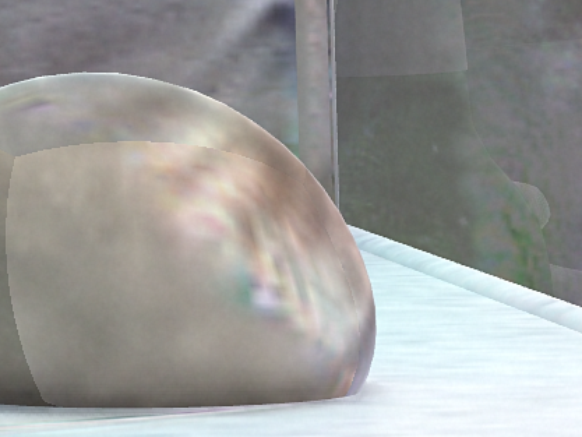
[request] Report the depth value at the spot at <222, 338>.
[A] 14.1 cm
[B] 8.5 cm
[C] 23.4 cm
[D] 38.7 cm
[reply] [D] 38.7 cm
[request] In the actual world, the spot at <45, 309> is how far from the spot at <50, 268>? Give it in cm.
[reply] 0.5 cm
[request] What is the direct line distance between the spot at <78, 278> and the spot at <226, 394>?
[A] 2.3 cm
[B] 1.1 cm
[C] 0.5 cm
[D] 4.6 cm
[reply] [A] 2.3 cm
[request] Estimate depth: the spot at <20, 184>.
[A] 81.6 cm
[B] 38.3 cm
[reply] [B] 38.3 cm
[request] How far does the spot at <222, 338> sit from the spot at <337, 342>?
[A] 1.5 cm
[B] 3.2 cm
[reply] [A] 1.5 cm
[request] Report the depth value at the spot at <337, 342>.
[A] 23.1 cm
[B] 67.3 cm
[C] 39.4 cm
[reply] [C] 39.4 cm
